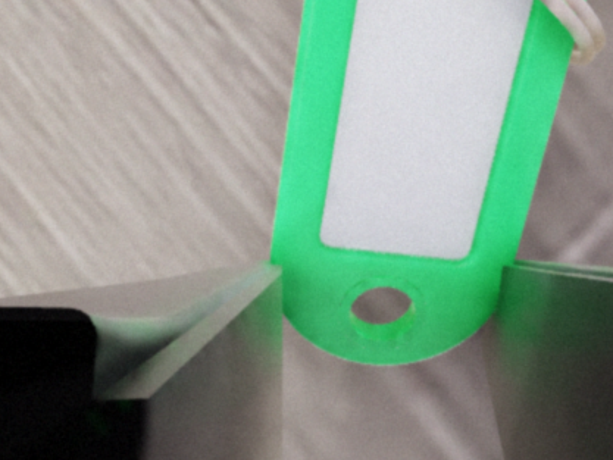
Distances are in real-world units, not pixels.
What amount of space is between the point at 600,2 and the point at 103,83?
73 millimetres

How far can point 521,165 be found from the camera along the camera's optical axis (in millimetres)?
80

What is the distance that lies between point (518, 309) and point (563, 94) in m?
0.064

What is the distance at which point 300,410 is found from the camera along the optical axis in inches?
4.99

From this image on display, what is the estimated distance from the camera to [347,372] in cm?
12.8

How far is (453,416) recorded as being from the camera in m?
0.127

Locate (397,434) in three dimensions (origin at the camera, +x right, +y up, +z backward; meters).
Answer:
(0.012, -0.027, -0.127)

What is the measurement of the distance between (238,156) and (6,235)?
0.034 metres

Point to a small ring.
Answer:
[587,46]

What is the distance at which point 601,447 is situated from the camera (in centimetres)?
6.1

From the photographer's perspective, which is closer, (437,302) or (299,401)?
(437,302)

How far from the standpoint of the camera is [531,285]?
7.6 centimetres

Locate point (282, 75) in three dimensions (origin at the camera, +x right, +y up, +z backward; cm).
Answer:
(-0.3, 2.2, -13.4)

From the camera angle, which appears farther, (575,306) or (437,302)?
(437,302)

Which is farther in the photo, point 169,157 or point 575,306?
point 169,157

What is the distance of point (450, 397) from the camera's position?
0.419 feet

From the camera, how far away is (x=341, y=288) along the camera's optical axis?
86mm

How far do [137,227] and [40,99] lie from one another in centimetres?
2.4
